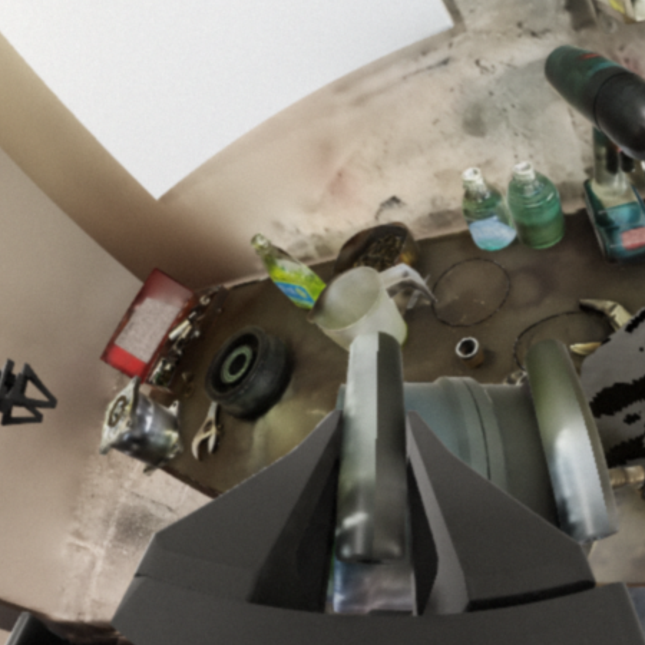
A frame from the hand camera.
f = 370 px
range to point (119,367): 0.75m
direct distance the white measuring jug at (359,295)–point (123,402): 0.45m
the red box at (158,293) to point (644,449) dist: 0.93m
viewer distance to the white measuring jug at (359,295): 0.45m
the red box at (158,293) observed depth: 0.84m
